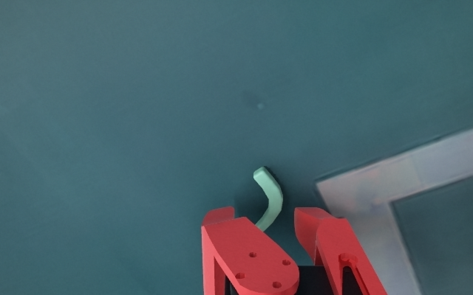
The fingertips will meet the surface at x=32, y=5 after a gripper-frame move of 3.1 inches to the left, 3.0 inches up and 0.4 inches forward.
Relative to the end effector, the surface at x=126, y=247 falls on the left.
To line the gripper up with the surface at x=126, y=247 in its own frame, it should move 2.3 inches to the left and 1.1 inches down.
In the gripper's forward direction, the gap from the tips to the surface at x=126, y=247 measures 0.7 inches.
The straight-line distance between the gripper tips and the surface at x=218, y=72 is 2.2 inches.
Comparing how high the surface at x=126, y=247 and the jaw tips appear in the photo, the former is lower.
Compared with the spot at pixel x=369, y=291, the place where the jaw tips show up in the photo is higher.
